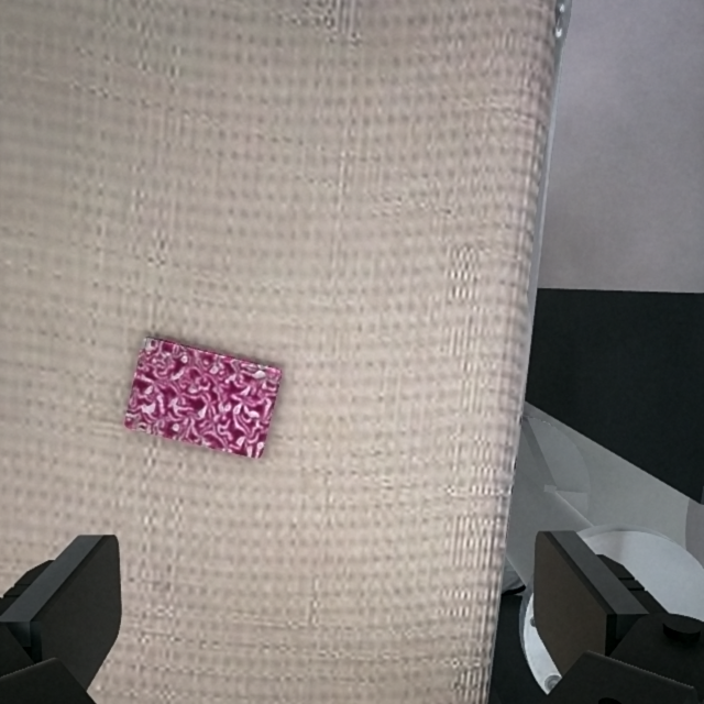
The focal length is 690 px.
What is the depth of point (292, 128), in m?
0.420
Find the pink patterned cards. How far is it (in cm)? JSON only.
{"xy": [233, 417], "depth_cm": 43.0}
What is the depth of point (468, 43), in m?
0.419
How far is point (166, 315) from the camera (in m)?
0.428
